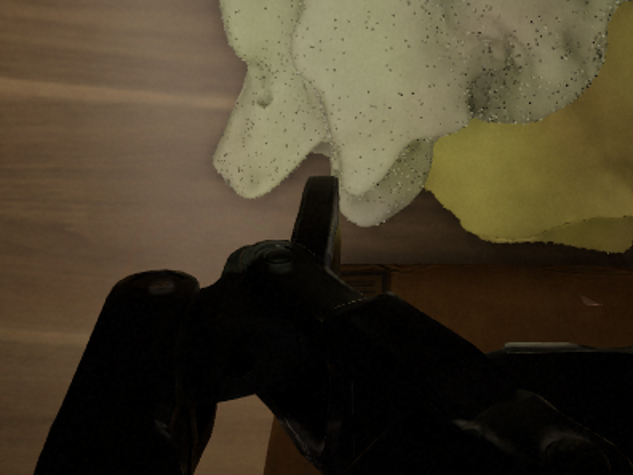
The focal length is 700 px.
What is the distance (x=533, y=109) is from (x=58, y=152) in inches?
9.96

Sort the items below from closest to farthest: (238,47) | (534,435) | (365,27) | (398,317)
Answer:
1. (534,435)
2. (398,317)
3. (365,27)
4. (238,47)

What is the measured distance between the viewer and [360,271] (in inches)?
15.69

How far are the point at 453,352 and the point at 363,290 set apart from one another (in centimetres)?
29.1

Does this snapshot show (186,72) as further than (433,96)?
Yes

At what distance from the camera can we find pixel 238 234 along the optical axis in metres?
0.404

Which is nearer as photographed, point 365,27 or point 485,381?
point 485,381

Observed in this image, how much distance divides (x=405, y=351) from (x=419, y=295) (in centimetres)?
28.8

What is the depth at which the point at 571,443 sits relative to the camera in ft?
0.239

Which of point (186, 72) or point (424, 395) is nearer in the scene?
point (424, 395)

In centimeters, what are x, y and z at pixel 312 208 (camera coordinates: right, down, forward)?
(-0.1, -0.6, 13.9)

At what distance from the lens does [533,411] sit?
0.080 m

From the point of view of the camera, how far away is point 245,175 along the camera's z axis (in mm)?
372

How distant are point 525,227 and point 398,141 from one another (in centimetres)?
9.8

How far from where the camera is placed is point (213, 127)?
1.228 ft

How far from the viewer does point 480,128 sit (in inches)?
13.81

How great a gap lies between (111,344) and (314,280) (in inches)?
1.22

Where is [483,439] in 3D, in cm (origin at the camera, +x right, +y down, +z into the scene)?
(1.8, 2.2, 7.6)

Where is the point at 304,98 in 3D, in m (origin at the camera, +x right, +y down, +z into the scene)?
(-0.006, -0.068, 0.342)

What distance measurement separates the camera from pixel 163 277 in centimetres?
11.8

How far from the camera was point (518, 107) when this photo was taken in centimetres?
28.0

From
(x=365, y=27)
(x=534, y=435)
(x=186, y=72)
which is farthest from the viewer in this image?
(x=186, y=72)
